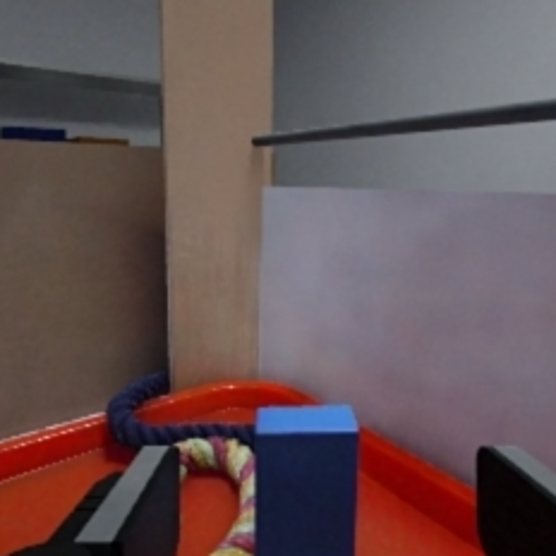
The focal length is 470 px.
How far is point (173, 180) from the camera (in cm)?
33.1
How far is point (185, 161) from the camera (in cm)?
33.5
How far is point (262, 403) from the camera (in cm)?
35.6
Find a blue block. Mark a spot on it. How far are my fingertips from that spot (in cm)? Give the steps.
Where the fingertips would meet: at (329, 495), depth ≈ 9.7 cm
Blue block: at (303, 444), depth ≈ 13.0 cm
Forward = object depth − fingertip depth = 13.0 − 9.7 = 3.3 cm
Right of the fingertips ≈ -0.3 cm
Down from the fingertips ≈ 0.3 cm
Total distance = √(forward² + right² + down²) = √(3.3² + (-0.3)² + 0.3²) = 3.3 cm
